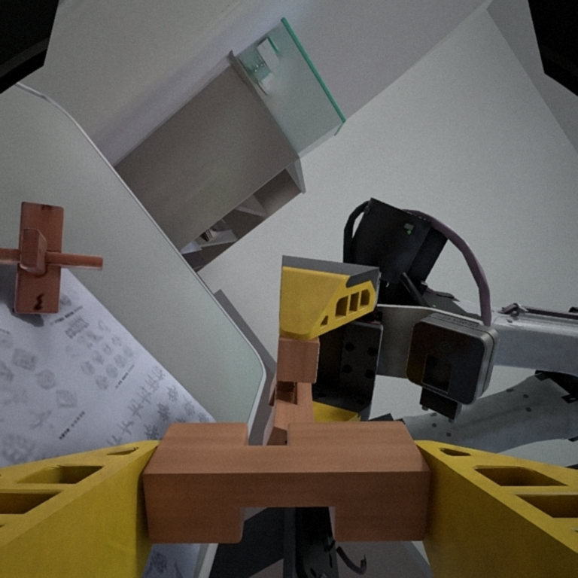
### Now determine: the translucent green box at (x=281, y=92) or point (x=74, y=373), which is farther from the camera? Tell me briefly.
The translucent green box at (x=281, y=92), by depth.

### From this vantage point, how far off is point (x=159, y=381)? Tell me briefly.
Roughly 357 mm.

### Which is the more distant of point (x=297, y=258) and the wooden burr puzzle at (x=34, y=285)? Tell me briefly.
The wooden burr puzzle at (x=34, y=285).

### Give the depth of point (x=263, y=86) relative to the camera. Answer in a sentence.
I'd estimate 913 mm.

